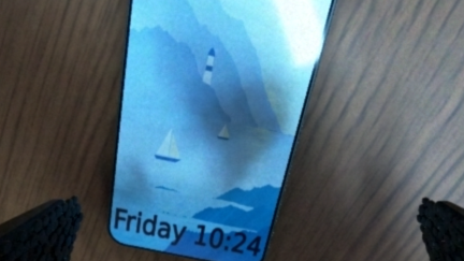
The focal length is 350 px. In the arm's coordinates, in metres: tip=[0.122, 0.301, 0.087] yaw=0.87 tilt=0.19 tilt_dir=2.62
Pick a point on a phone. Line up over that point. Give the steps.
Phone: at (231, 3)
Where the gripper would land: (253, 142)
Gap right in the image ≈ -0.009 m
Gap up in the image ≈ 0.055 m
Image right, in the arm's axes = (cos(yaw), sin(yaw)) = (cos(0.87), sin(0.87)) = (0.645, 0.764)
Image up, in the arm's axes = (-sin(yaw), cos(yaw)) = (-0.764, 0.645)
Move = gap right × image right + gap up × image up = -0.009 × (0.645, 0.764) + 0.055 × (-0.764, 0.645) = (-0.048, 0.029) m
New position = tip + move = (0.122, 0.301) + (-0.048, 0.029) = (0.074, 0.330) m
Distance to move = √((-0.048)² + 0.029²) = 0.056 m
Already lined up (within 0.02 m)? 0.056 ≥ 0.02, so no
